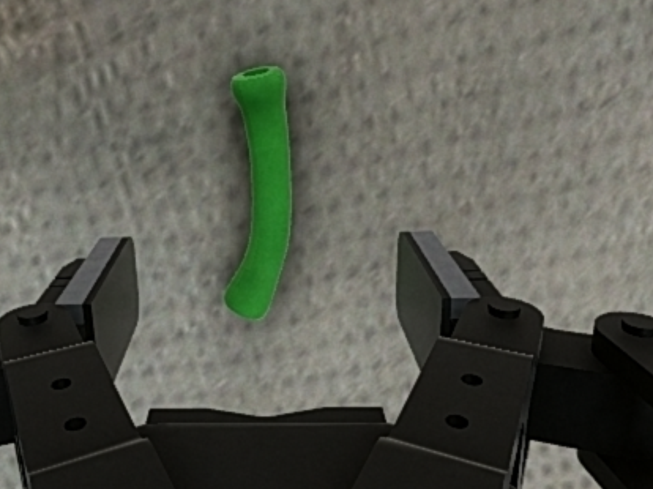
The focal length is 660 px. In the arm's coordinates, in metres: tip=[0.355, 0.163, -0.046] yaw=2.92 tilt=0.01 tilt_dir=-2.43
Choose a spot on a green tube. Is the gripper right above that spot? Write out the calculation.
Green tube: pixel (259, 123)
Spot straight below the gripper: (264, 206)
Error right in the image ≈ -0.001 m
Error up in the image ≈ 0.026 m
Image right, in the arm's axes = (cos(yaw), sin(yaw)) = (cos(2.92), sin(2.92)) = (-0.976, 0.220)
Image up, in the arm's axes = (-sin(yaw), cos(yaw)) = (-0.220, -0.976)
Move = error right × image right + error up × image up = -0.001 × (-0.976, 0.220) + 0.026 × (-0.220, -0.976) = (-0.005, -0.026) m
Goal = tip + move = (0.355, 0.163) + (-0.005, -0.026) = (0.350, 0.137) m
Length of the move = √((-0.005)² + (-0.026)²) = 0.026 m
Lined up (within 0.02 m)? 0.026 ≥ 0.02, so no
